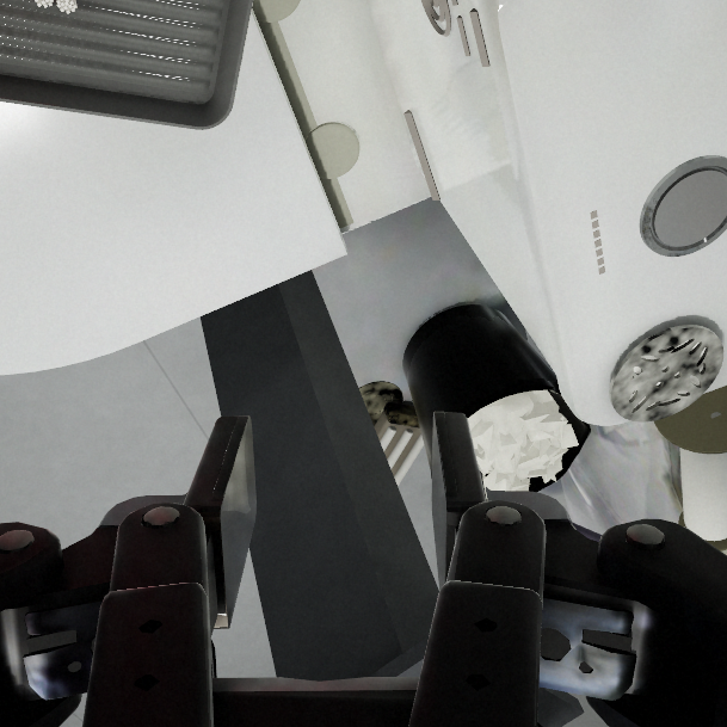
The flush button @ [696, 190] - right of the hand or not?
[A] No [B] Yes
[B]
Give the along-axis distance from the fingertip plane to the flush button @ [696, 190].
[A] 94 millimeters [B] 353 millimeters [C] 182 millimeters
[B]
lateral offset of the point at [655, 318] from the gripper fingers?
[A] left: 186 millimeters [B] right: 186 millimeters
[B]
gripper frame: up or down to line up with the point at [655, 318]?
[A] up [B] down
[B]
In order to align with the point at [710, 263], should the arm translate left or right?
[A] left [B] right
[B]
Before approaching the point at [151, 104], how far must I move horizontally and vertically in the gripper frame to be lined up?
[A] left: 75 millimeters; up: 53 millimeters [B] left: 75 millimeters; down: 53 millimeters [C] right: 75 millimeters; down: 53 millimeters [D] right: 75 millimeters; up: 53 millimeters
[A]
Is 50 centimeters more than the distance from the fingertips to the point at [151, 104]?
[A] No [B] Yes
[B]
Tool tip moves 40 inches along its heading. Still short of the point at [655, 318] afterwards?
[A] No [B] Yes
[A]
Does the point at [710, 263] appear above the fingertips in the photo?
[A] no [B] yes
[B]
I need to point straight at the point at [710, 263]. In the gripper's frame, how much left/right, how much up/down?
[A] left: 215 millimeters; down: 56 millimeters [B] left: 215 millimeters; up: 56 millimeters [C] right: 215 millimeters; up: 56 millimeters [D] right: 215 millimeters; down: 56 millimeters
[D]
